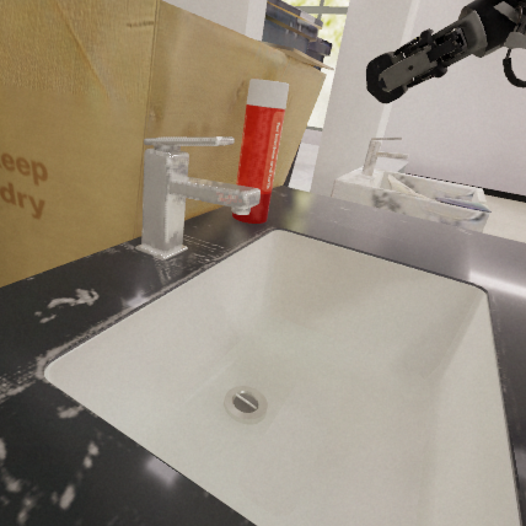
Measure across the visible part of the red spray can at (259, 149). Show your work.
Physical size ≈ 17.8 cm
Endpoints: (250, 223), (265, 107)
Size in pixels = sqrt((265 - 250)^2 + (223 - 107)^2) = 117 px
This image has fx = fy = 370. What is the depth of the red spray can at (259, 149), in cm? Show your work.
Distance from the camera = focal length * physical size / size in pixels = 370 * 17.8 / 117 = 56.3 cm
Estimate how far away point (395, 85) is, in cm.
38.4
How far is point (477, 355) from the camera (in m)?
0.398
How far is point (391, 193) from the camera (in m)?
1.168
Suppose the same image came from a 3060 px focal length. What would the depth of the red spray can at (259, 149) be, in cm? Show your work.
Distance from the camera = focal length * physical size / size in pixels = 3060 * 17.8 / 117 = 465.5 cm
